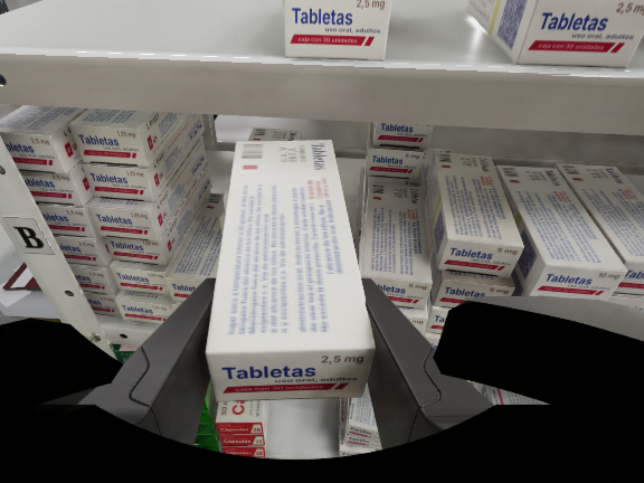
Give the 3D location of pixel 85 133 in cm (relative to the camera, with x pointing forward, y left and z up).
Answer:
(23.1, 14.0, 6.4)

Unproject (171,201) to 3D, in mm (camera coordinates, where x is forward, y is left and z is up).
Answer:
(284, 108, 28)

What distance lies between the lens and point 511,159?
0.541 meters

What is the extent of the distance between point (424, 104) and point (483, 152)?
41.0 centimetres

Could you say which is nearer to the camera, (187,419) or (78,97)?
(187,419)

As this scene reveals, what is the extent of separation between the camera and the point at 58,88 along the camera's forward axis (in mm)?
185

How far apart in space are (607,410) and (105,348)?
1.222 feet

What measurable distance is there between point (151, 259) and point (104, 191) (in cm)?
5.7

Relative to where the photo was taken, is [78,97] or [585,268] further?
[585,268]

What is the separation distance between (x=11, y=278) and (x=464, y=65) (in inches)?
76.36

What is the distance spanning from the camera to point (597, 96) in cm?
17.4

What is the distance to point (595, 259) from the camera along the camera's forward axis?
0.235 metres

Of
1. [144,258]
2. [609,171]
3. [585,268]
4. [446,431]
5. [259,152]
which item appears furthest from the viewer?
[609,171]

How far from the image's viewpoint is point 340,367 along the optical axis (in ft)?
0.350

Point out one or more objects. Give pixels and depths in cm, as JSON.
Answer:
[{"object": "white medicine carton", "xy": [57, 187], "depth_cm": 24.4}]

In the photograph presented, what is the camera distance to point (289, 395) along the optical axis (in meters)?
0.115

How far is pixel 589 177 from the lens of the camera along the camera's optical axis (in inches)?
11.90

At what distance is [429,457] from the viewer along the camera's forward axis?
16 mm
